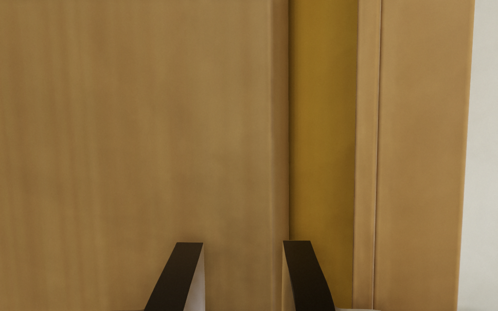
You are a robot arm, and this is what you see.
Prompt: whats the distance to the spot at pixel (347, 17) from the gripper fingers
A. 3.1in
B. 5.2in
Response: A

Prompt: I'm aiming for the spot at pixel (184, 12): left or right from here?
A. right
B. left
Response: B

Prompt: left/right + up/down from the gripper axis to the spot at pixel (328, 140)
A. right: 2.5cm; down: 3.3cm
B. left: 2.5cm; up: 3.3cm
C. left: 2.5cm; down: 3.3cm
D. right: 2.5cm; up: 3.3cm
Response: D

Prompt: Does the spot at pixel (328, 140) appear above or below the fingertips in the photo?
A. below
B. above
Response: B

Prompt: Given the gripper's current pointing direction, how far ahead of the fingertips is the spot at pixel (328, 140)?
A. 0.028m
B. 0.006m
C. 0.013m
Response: A

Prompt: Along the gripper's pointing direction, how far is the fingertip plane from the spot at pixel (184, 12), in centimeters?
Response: 2.5cm.

